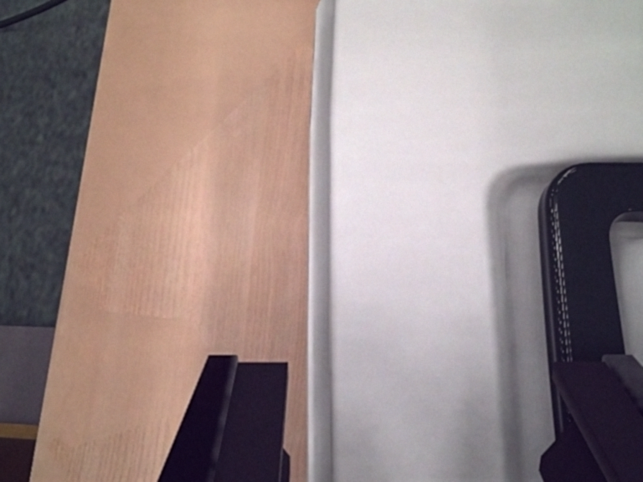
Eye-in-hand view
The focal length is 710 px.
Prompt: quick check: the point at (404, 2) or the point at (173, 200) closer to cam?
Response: The point at (404, 2)

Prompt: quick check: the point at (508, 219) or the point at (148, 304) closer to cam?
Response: The point at (508, 219)

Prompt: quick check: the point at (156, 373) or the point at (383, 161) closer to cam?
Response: The point at (383, 161)

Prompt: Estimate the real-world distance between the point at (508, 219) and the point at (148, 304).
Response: ~19.1 cm

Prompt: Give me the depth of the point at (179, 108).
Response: ~32.4 cm

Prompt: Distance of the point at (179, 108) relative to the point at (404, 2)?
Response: ~18.8 cm

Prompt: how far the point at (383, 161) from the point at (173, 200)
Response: ~18.3 cm

